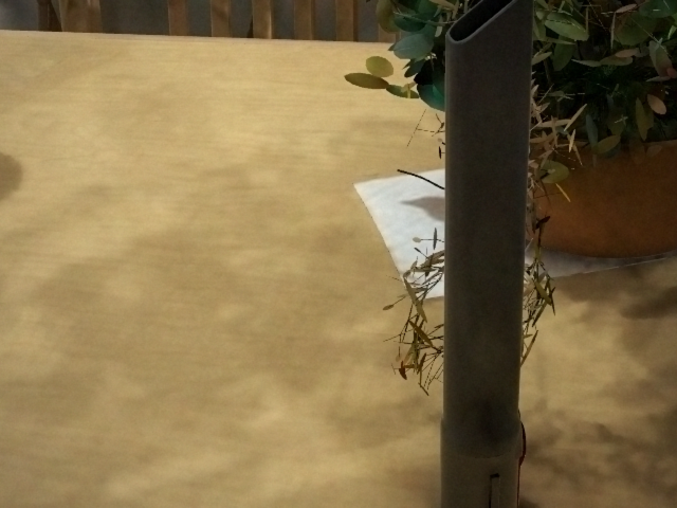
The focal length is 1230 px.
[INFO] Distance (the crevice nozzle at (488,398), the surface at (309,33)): 83.0 centimeters
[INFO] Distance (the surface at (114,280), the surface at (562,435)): 28.5 centimeters
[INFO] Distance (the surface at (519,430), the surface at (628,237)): 21.3 centimeters
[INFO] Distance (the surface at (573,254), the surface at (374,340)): 13.8 centimeters
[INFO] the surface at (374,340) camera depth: 67.1 centimeters
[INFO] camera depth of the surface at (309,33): 128.7 centimeters
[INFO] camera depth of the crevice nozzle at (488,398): 51.5 centimeters
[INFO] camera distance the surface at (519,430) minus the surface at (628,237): -17.5 centimeters
